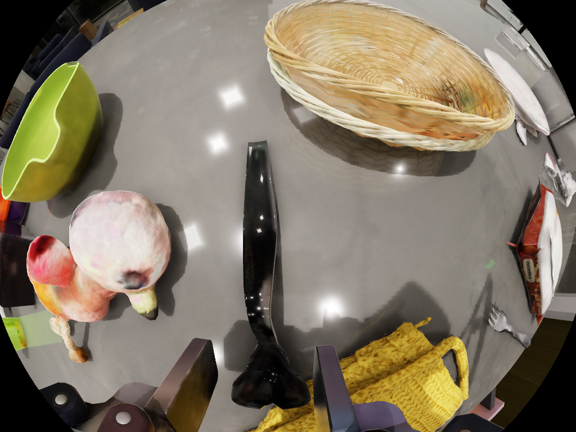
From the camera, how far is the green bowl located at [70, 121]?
~0.105 meters
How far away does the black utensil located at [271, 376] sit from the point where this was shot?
~0.129 meters
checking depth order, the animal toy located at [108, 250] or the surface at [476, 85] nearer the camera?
The animal toy located at [108, 250]
